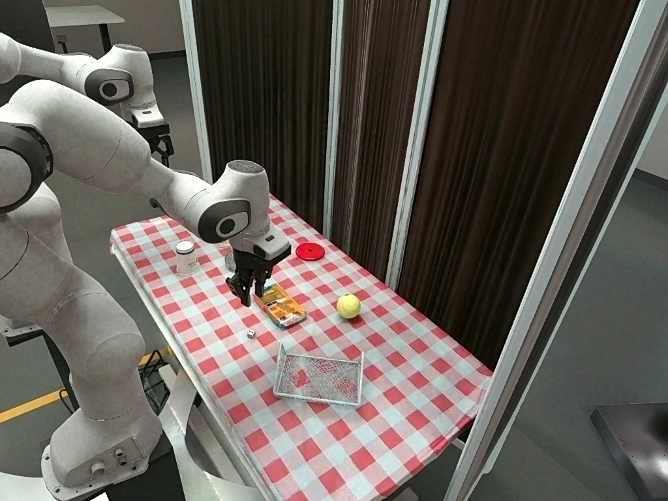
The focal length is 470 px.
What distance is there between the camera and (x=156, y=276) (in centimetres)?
141.1

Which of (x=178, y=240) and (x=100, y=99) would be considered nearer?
(x=100, y=99)

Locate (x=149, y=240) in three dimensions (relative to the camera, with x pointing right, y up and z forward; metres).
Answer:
(-0.612, 0.033, 1.556)

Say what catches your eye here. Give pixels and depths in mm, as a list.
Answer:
- white cup (190,264): 1417 mm
- snack package (278,311): 1289 mm
- red round disc (316,253): 1537 mm
- wire mesh holder (284,353): 1178 mm
- yellow tennis ball (349,307): 1275 mm

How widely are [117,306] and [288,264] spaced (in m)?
0.765

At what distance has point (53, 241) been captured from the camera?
3.706 ft

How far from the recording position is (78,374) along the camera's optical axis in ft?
2.414

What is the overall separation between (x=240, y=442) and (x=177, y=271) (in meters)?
0.617

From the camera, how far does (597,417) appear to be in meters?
1.895

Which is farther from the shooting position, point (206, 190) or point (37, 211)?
point (37, 211)

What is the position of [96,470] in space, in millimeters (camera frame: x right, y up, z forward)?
(-442, -410, 876)

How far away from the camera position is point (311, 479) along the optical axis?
3.071 ft

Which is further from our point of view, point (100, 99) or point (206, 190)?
point (100, 99)

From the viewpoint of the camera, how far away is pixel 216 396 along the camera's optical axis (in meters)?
1.081

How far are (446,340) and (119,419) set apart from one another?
0.802 m

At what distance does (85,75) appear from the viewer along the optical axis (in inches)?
42.47

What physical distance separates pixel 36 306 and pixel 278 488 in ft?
1.835

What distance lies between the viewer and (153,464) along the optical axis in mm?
968
